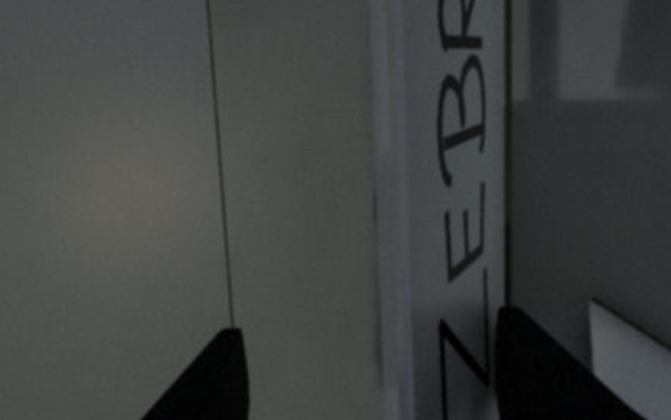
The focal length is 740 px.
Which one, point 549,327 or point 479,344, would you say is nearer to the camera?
point 479,344

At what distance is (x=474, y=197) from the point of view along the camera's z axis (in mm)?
101

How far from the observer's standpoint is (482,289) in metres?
0.108

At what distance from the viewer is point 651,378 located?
184 mm

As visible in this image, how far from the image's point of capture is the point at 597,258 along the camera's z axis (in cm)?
19.2

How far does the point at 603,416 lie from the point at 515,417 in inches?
1.05

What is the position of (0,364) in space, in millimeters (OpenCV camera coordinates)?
(-90, 42, 202)

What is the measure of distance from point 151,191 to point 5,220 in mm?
39

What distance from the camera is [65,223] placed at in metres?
0.192

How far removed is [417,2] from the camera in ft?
0.250

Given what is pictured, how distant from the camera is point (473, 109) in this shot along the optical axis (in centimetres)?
9.7

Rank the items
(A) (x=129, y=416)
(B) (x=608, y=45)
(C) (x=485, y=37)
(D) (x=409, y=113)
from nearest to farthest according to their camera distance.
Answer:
(D) (x=409, y=113)
(C) (x=485, y=37)
(B) (x=608, y=45)
(A) (x=129, y=416)

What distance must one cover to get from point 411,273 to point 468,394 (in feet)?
0.105

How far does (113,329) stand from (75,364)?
15 mm

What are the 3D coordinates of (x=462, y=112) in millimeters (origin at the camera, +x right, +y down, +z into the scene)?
(16, -12, 93)

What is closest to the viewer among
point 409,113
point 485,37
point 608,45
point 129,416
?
point 409,113

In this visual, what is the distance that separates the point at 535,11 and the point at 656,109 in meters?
0.039

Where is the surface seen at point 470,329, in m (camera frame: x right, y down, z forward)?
(0.019, 0.016, 0.103)

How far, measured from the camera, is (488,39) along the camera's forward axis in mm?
102

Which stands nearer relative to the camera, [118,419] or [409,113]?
[409,113]

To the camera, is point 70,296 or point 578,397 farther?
point 70,296

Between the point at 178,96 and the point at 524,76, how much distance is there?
86 mm

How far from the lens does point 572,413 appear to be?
79 millimetres
